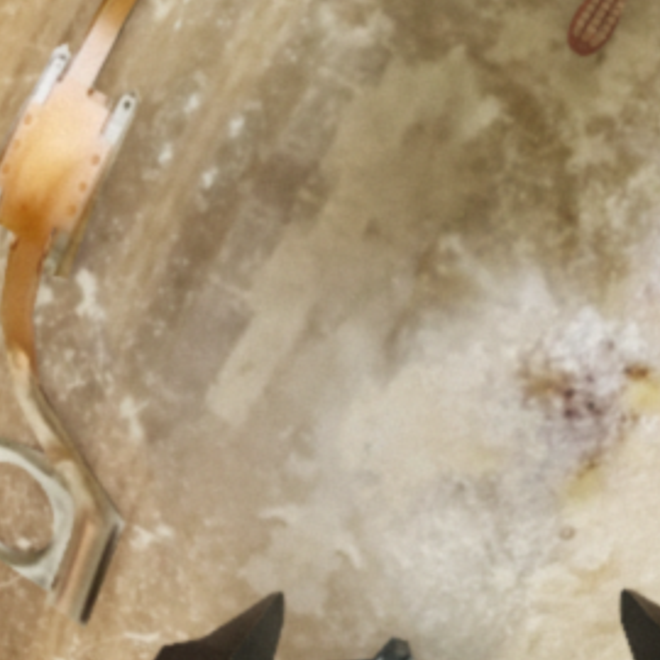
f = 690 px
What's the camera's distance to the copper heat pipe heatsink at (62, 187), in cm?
18.5cm

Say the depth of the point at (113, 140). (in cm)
18.2cm

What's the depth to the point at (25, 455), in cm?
20.1cm

